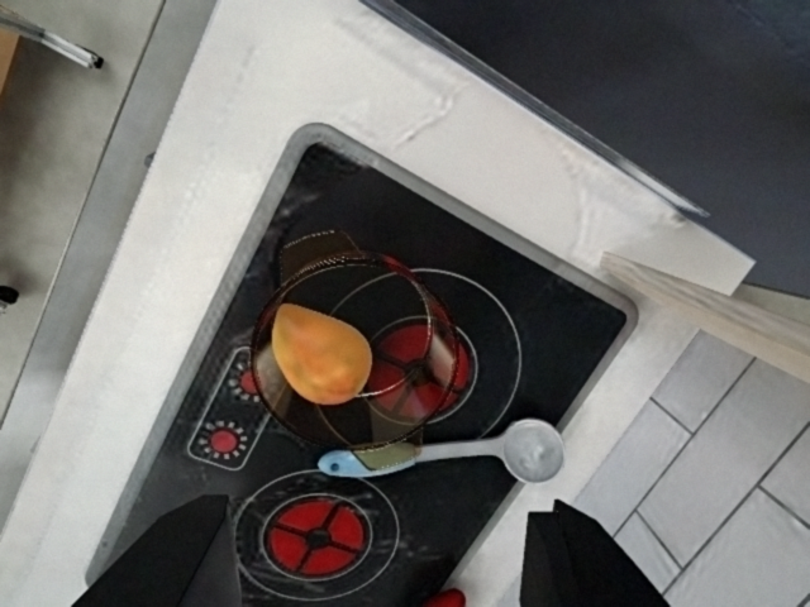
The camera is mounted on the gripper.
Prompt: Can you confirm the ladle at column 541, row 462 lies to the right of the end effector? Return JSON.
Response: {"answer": true}

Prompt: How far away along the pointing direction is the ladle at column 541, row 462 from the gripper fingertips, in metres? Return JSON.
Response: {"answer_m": 0.141}

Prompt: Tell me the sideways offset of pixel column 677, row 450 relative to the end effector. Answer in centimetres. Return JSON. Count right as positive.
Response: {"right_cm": 14.1}

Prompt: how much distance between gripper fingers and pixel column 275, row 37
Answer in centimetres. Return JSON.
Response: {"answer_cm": 18.8}

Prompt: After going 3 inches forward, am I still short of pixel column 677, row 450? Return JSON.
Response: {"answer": true}

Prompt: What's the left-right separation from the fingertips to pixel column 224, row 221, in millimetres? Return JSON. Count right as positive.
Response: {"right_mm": -76}

